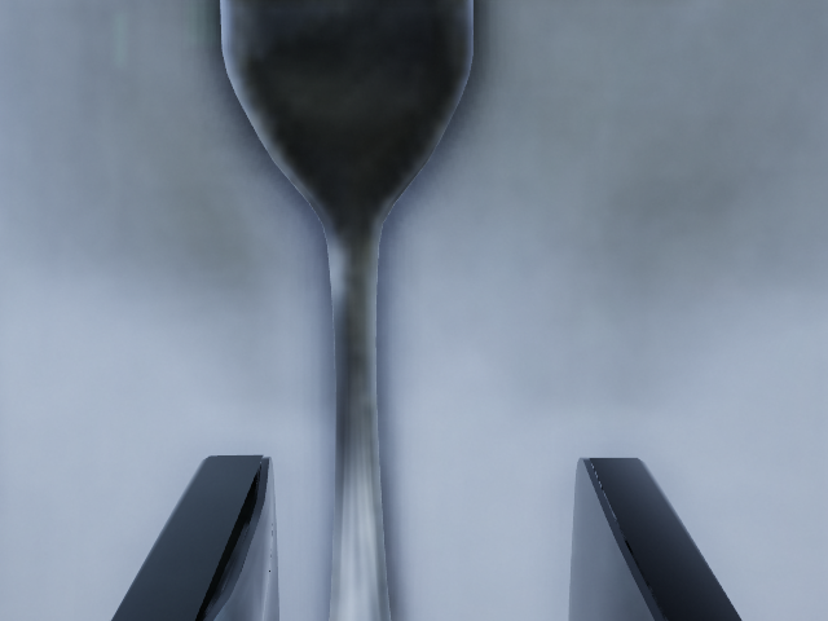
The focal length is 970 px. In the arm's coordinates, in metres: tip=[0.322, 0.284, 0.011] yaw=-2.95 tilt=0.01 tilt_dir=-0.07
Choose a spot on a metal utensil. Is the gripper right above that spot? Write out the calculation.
Metal utensil: at (326, 92)
Spot straight below the gripper: (427, 437)
Error right in the image: about -0.011 m
Error up in the image: about 0.045 m
Image right, in the arm's axes = (cos(yaw), sin(yaw)) = (cos(-2.95), sin(-2.95)) = (-0.982, -0.190)
Image up, in the arm's axes = (-sin(yaw), cos(yaw)) = (0.190, -0.982)
Move = error right * image right + error up * image up = -0.011 * (-0.982, -0.190) + 0.045 * (0.190, -0.982) = (0.019, -0.042) m
Goal = tip + move = (0.322, 0.284) + (0.019, -0.042) = (0.341, 0.242) m
Length of the move = sqrt(0.019^2 + (-0.042)^2) = 0.046 m
Lined up (within 0.02 m)? 0.046 >= 0.02, so no
